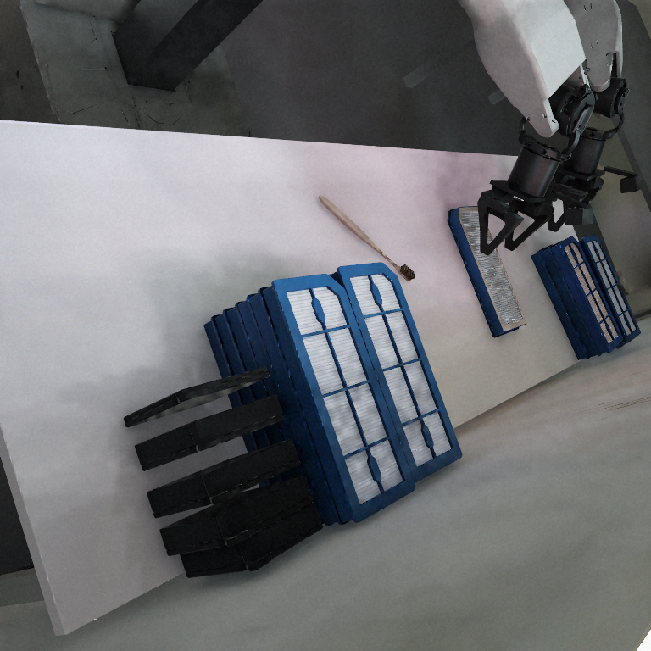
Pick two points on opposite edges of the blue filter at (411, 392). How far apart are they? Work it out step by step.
True size ≈ 20.7 cm
Edges: (359, 264), (442, 468)
Size in pixels = √((442 − 359)² + (468 − 264)²) = 220 px
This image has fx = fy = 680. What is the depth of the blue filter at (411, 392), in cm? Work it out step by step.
Depth = focal length × true size / size in pixels = 680 × 20.7 / 220 = 64.0 cm
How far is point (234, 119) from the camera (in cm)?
159.5
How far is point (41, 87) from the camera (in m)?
1.265
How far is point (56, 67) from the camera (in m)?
1.287
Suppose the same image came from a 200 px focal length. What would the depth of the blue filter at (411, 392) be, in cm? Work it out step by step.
Depth = focal length × true size / size in pixels = 200 × 20.7 / 220 = 18.8 cm
